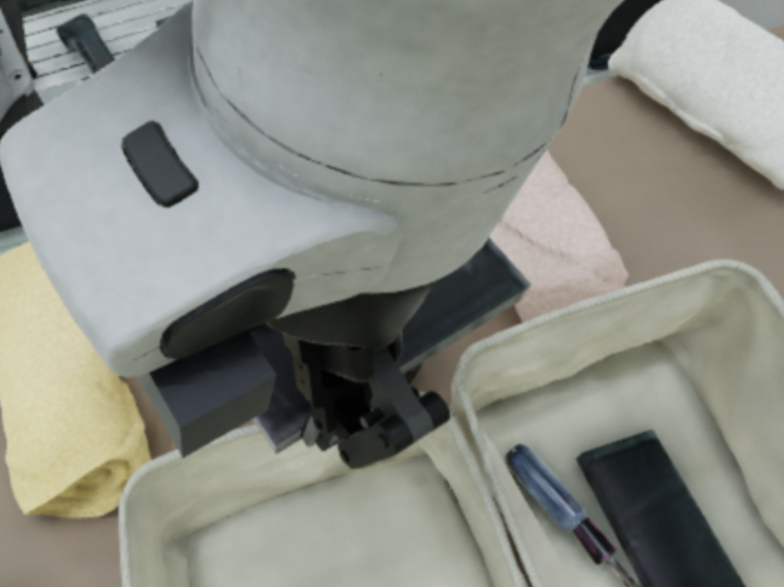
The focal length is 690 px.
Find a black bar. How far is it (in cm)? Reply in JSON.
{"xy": [645, 535], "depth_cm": 49.1}
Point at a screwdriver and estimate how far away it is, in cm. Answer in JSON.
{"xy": [584, 530], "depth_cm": 49.2}
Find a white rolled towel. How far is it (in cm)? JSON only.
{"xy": [716, 65], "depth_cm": 61.1}
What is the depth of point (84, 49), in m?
0.96
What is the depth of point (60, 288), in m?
0.14
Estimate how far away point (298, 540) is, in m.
0.53
